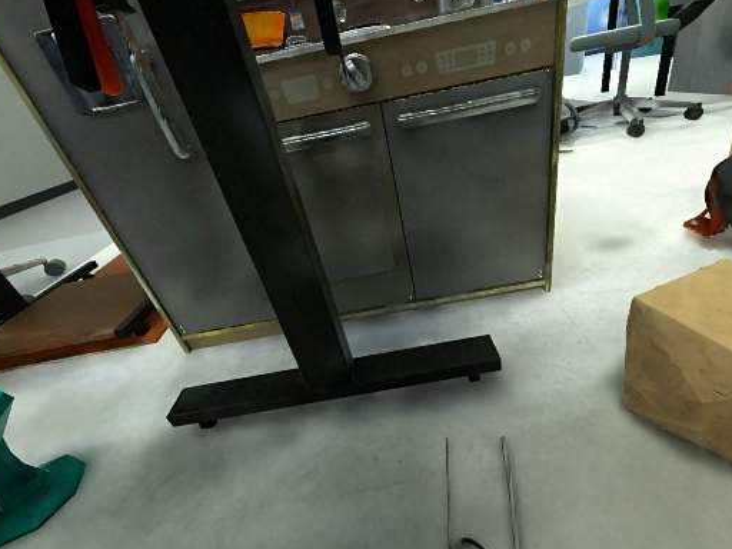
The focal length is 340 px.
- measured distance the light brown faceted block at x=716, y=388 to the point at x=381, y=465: 43.7 cm
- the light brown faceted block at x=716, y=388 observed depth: 35.8 cm
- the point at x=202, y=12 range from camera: 33.8 cm
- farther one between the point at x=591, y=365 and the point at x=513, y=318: The point at x=513, y=318
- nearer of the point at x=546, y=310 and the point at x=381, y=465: The point at x=381, y=465
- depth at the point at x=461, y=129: 60.9 cm
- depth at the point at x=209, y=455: 62.4 cm
